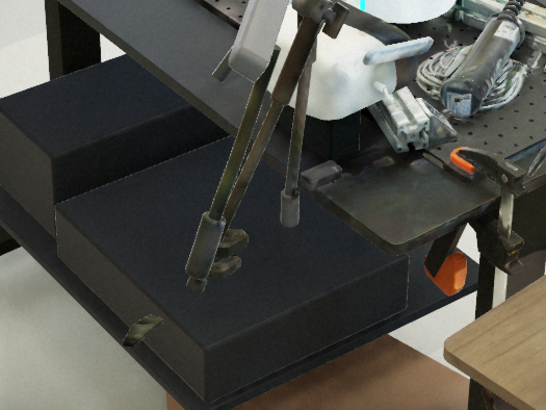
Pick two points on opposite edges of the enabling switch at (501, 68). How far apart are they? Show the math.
Real size ≈ 8.2 cm
Edges: (477, 39), (519, 90)
Size in the image = √((519 - 477)² + (90 - 39)²) = 66 px
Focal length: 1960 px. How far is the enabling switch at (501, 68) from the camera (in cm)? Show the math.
Distance = focal length · real size / size in the image = 1960 · 8.2 / 66 = 243.5 cm
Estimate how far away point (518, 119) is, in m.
2.33
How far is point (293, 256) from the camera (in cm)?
284.8
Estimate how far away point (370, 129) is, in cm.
233.0
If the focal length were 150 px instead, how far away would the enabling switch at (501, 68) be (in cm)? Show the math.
Distance = focal length · real size / size in the image = 150 · 8.2 / 66 = 18.6 cm
